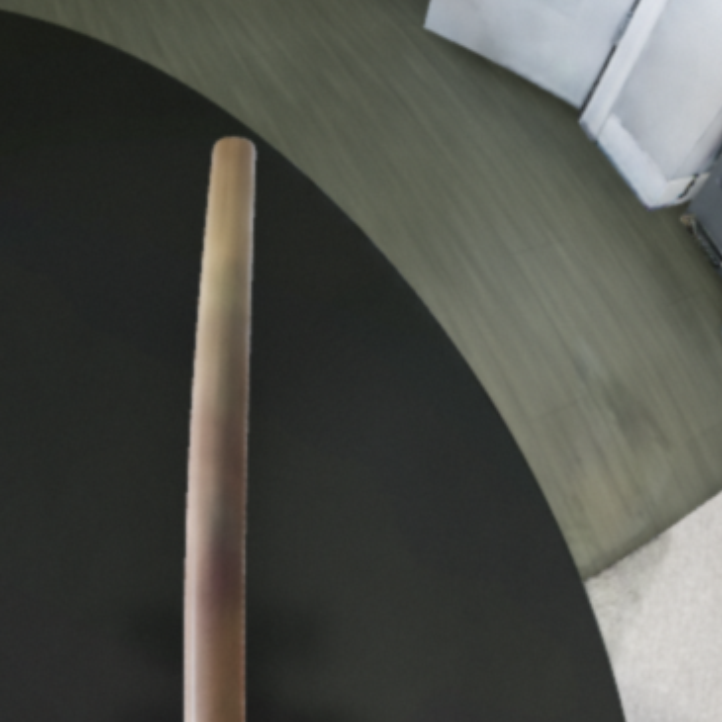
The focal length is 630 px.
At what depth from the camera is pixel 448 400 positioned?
0.195m

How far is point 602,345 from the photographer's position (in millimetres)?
1158

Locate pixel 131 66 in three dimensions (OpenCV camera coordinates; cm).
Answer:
(-9.5, -13.2, 24.2)

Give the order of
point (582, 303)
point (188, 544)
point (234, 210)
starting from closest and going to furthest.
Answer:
point (188, 544), point (234, 210), point (582, 303)

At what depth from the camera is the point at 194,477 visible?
9.2 cm

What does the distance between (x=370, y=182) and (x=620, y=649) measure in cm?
97.2

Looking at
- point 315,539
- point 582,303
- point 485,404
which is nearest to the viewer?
point 315,539

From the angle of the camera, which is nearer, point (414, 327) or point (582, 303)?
point (414, 327)

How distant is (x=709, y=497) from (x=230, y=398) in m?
1.212

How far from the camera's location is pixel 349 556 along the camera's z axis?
168 millimetres

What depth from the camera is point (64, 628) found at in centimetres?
14.5

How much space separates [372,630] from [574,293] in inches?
44.90

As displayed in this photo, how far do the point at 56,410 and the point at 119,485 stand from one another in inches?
1.24

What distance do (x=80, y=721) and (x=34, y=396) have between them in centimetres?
9.7

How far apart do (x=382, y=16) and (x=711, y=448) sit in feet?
4.286

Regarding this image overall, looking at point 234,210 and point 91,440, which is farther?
point 91,440

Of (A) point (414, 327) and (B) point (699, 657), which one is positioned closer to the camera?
(A) point (414, 327)

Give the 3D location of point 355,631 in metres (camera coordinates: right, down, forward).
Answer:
(0.000, 0.073, 0.159)

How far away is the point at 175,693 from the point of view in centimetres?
14.3

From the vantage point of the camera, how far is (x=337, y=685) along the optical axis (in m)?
0.152

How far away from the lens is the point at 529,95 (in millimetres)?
1463

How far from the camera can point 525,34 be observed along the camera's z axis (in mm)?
1349

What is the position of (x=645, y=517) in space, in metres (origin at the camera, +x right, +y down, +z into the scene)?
(0.516, 0.264, 1.020)
